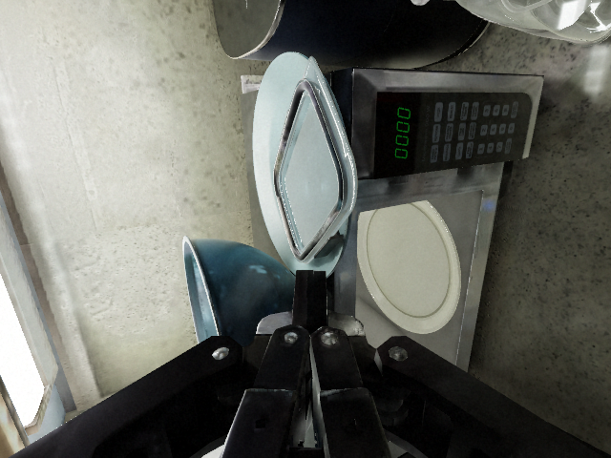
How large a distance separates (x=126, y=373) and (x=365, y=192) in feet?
1.897

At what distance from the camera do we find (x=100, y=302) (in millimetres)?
574

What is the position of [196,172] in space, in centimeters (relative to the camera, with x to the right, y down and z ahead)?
(-18.9, -9.9, 58.1)

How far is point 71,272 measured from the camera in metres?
0.542

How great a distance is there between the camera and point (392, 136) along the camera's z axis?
0.286 metres

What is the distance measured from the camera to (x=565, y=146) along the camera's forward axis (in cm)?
37.6

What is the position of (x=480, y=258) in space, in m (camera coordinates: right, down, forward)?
(0.249, 0.041, 0.461)

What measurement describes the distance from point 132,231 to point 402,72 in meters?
0.489

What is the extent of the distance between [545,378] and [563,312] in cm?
10.7

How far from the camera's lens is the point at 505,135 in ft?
1.151

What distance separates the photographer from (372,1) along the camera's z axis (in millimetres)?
352

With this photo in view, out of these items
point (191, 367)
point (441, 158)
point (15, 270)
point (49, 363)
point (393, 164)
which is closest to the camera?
point (191, 367)

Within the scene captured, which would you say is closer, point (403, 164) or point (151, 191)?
point (403, 164)

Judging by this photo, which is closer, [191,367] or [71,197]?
[191,367]

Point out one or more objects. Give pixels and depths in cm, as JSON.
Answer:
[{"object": "clear lunch box lid", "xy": [312, 115], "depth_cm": 28.3}]

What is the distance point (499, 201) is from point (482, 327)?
0.210 m

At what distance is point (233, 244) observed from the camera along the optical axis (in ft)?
1.227

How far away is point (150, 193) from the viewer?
0.559 m
